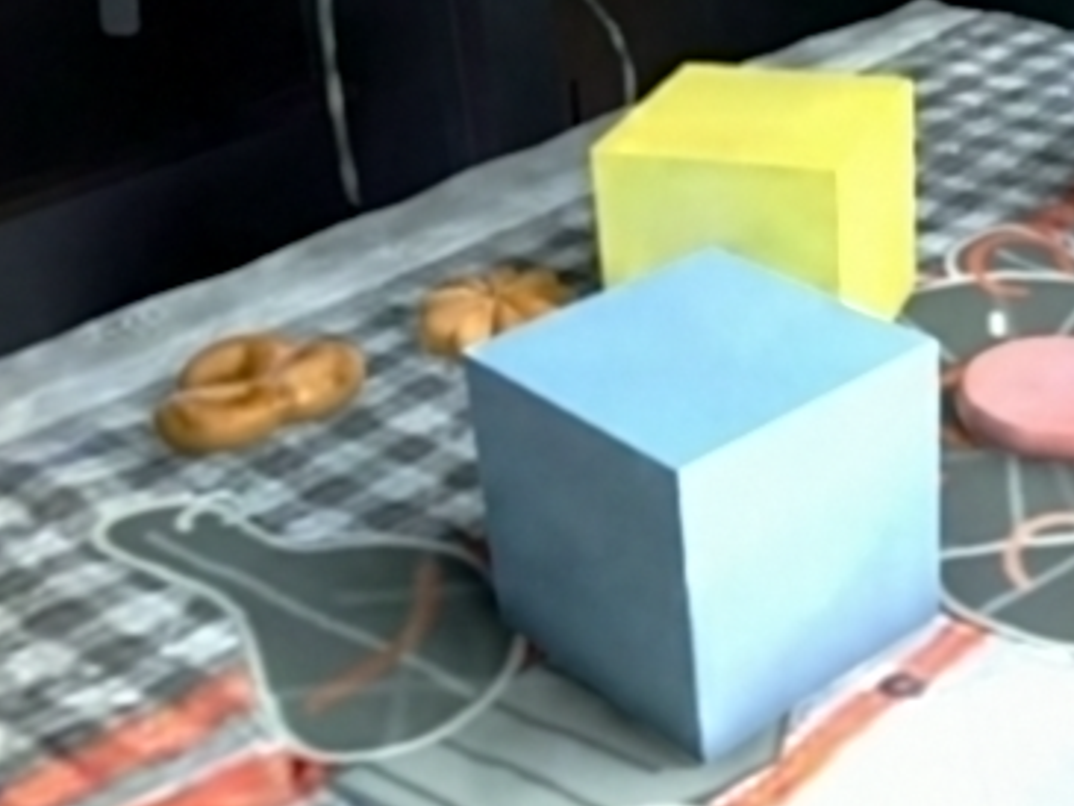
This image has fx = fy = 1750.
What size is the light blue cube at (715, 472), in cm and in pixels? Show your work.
Physical size ≈ 9.0 cm
Endpoints: (684, 259), (754, 731)
Apparent size = √((754 − 684)² + (731 − 259)²) = 477 px
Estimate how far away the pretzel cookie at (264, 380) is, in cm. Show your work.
Physical size ≈ 4.9 cm
Endpoints: (153, 418), (358, 350)
Apparent size = √((358 − 153)² + (418 − 350)²) = 216 px
Depth = focal length × physical size / apparent size = 1750 × 4.9 / 216 = 39.7 cm
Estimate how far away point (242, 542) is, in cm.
36.9
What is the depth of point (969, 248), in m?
0.48
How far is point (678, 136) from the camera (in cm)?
40.5
